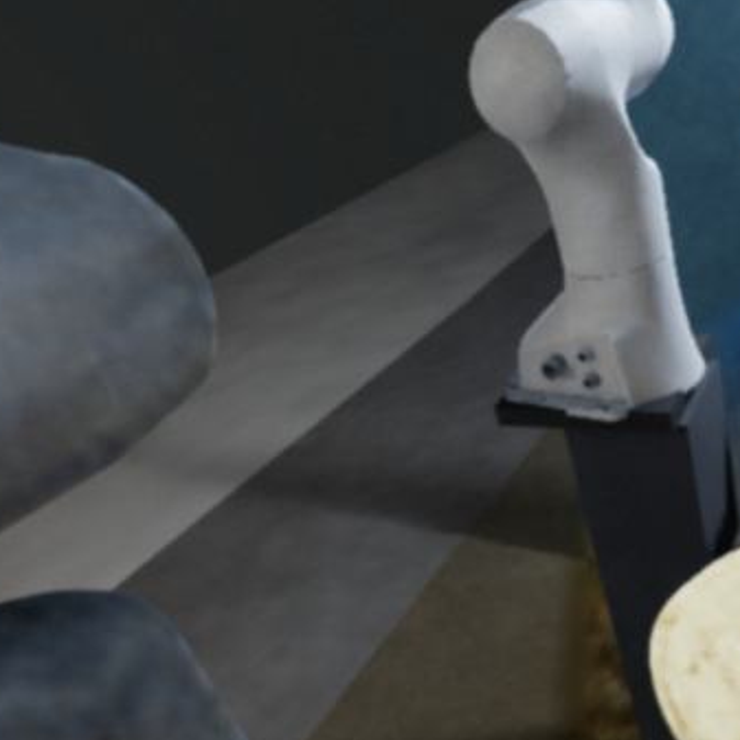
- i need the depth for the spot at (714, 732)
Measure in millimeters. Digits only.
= 390
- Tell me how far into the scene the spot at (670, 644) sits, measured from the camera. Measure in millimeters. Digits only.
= 454
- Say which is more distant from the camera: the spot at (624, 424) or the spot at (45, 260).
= spot at (624, 424)
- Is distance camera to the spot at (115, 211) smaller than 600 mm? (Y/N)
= Y
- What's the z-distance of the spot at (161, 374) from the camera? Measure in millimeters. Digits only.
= 260
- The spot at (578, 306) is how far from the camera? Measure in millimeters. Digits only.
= 715
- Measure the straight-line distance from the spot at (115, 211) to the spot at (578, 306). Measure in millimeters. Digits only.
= 547
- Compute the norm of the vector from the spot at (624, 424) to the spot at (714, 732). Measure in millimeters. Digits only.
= 364
